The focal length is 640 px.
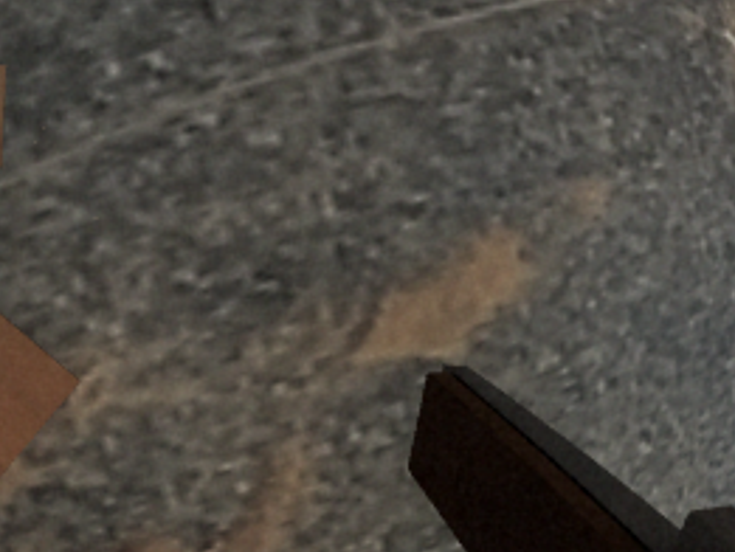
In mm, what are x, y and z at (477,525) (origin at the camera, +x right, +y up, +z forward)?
(14, -27, 69)

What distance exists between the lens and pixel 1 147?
154mm

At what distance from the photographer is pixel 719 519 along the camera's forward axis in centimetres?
4.4

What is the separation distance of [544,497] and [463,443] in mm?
18

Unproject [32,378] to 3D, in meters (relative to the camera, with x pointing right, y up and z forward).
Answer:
(-0.093, -0.028, 0.160)

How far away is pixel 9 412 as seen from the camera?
0.518 ft

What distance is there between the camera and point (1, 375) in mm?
157

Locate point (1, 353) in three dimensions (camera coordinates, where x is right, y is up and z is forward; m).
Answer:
(-0.101, -0.020, 0.157)

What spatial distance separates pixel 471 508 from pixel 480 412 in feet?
0.04

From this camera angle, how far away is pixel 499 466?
6.7 centimetres

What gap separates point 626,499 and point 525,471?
1.1cm

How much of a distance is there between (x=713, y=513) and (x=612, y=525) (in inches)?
0.40

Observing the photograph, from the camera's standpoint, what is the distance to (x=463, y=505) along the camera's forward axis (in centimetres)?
7.3

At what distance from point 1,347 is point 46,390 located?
0.059 ft

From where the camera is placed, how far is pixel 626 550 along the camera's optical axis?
0.05 m

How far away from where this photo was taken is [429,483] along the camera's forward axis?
0.270 feet

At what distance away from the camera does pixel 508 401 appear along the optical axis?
0.257 feet
